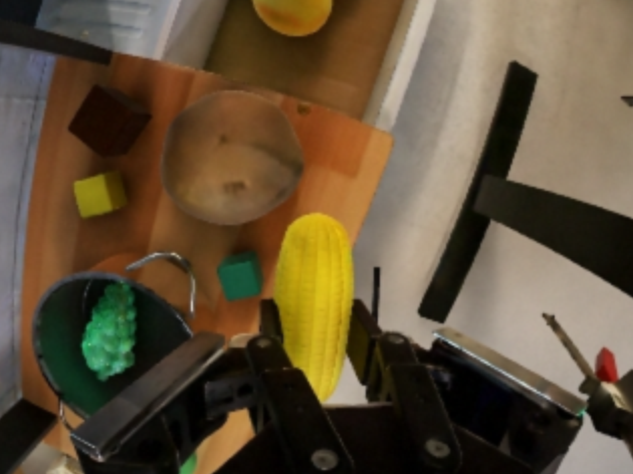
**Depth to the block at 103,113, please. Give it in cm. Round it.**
About 21 cm.

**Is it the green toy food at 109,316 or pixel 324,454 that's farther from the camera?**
The green toy food at 109,316.

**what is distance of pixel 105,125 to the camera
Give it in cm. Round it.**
About 21 cm.

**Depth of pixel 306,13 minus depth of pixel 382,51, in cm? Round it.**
About -4 cm.

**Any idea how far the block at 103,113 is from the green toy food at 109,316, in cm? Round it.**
About 14 cm.

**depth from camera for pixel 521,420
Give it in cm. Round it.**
About 9 cm.

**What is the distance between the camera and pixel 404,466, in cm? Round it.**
About 8 cm.

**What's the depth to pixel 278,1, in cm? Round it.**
About 27 cm.

